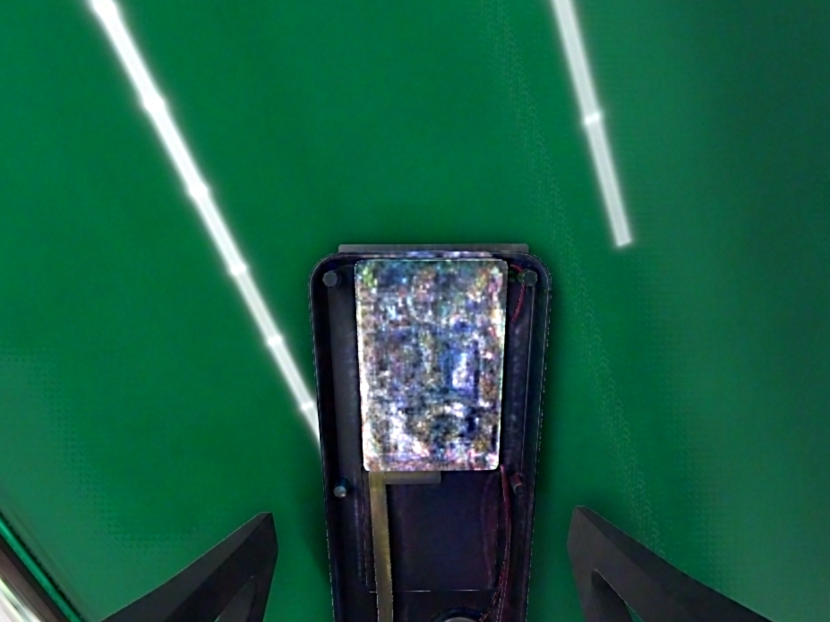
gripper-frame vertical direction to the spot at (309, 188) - Up
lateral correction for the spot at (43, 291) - Left
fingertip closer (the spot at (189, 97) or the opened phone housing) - The opened phone housing
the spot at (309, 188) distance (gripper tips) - 8.8 cm
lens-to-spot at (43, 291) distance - 10.4 cm
